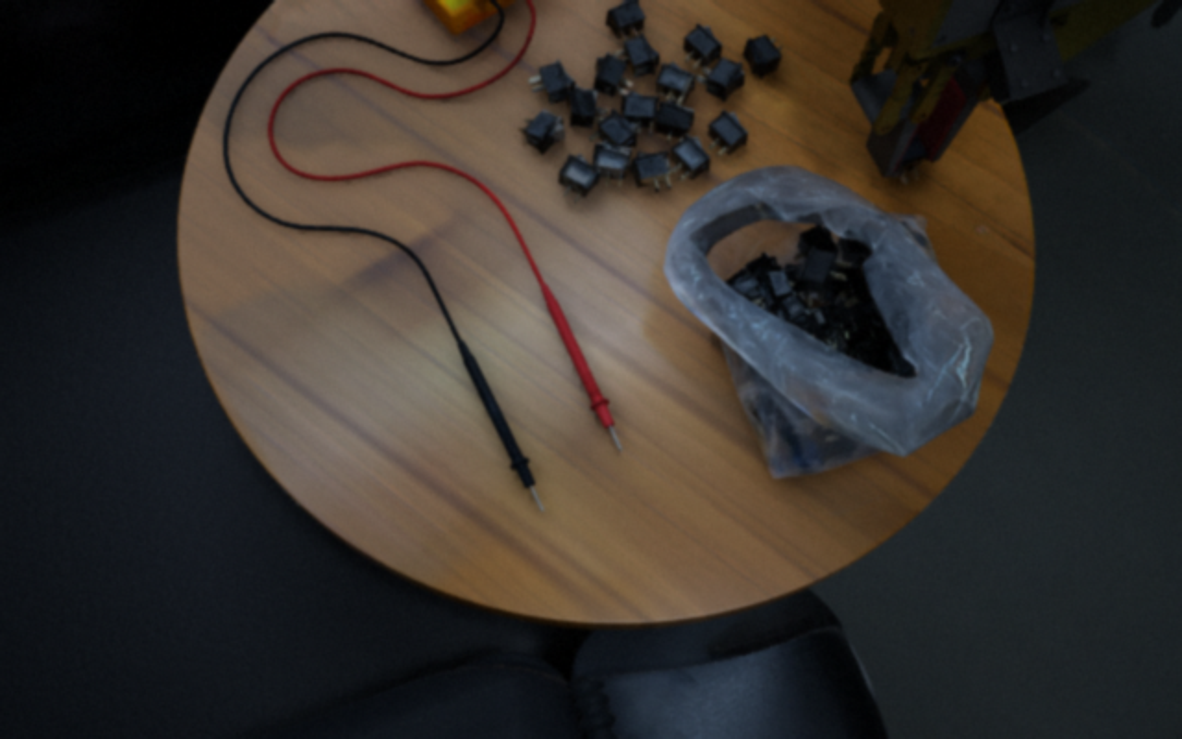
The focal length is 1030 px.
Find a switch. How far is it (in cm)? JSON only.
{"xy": [638, 56], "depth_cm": 60.7}
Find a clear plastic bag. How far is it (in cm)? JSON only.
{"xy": [830, 412], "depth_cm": 47.9}
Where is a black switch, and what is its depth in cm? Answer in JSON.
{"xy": [820, 276], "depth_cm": 53.5}
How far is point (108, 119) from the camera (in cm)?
70.2
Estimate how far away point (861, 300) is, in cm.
53.4
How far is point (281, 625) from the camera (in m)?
0.628
